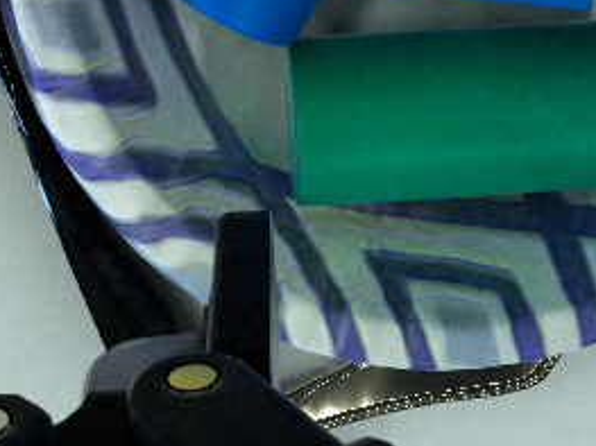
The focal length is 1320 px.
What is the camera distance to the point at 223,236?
0.501ft

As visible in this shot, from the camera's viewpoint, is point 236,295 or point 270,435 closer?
point 270,435

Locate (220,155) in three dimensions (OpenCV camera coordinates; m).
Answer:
(-0.014, -0.012, 0.234)

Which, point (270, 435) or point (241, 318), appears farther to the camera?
point (241, 318)

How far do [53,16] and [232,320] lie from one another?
0.280 feet

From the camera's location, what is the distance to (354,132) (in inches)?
8.59

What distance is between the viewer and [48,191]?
0.717ft

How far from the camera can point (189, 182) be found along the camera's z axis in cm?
22.4

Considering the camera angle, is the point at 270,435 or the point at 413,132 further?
the point at 413,132

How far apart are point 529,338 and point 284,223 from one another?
4.8 cm

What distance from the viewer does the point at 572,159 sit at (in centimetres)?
22.3

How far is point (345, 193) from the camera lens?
0.225 metres

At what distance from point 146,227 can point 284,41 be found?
1.49 inches

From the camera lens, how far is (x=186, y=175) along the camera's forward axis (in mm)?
224

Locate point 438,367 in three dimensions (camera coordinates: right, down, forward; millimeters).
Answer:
(25, 26, 232)

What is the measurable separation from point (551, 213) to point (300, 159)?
0.176ft

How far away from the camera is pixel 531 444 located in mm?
288
